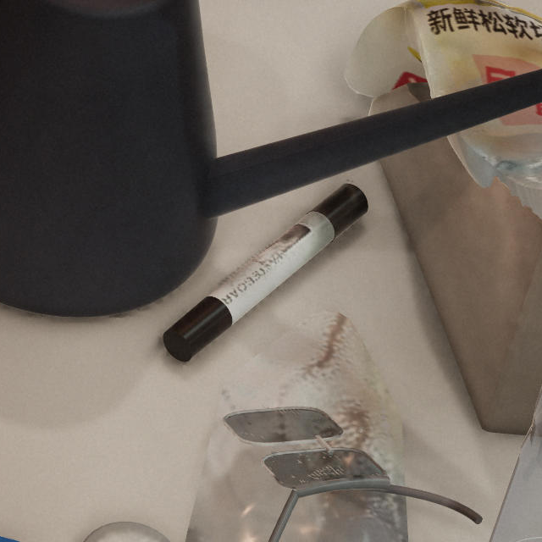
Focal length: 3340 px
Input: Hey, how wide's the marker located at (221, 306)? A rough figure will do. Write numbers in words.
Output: two centimetres
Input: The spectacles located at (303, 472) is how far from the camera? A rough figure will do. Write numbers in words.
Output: one hundred forty-one centimetres
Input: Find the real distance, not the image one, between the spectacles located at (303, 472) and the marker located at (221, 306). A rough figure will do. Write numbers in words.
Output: fourteen centimetres
